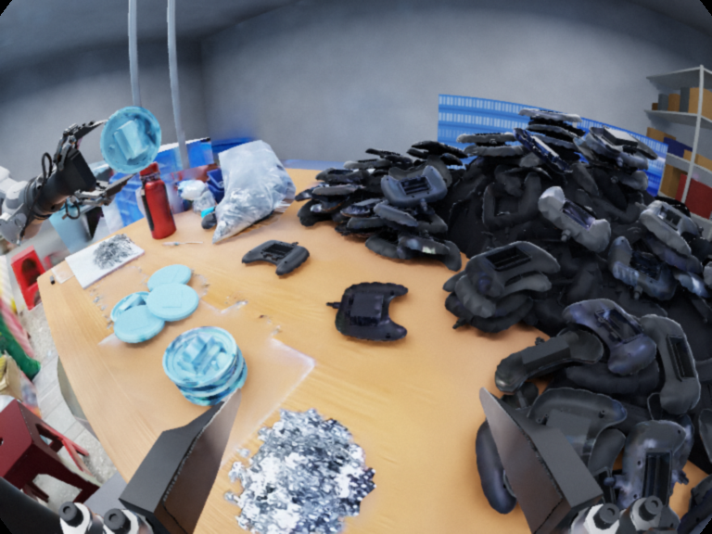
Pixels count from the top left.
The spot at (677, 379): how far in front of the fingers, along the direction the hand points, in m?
Estimated 0.039m.
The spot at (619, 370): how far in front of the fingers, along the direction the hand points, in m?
Estimated 0.075m.
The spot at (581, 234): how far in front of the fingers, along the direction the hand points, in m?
Estimated 0.222m.
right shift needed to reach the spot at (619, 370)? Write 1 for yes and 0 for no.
1
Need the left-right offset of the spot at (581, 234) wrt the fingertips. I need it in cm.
29.0cm to the right, more or less.
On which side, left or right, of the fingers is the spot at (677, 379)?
The answer is right.
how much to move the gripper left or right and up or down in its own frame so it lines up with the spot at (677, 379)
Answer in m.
Shift 0.327m to the right and 0.083m down.
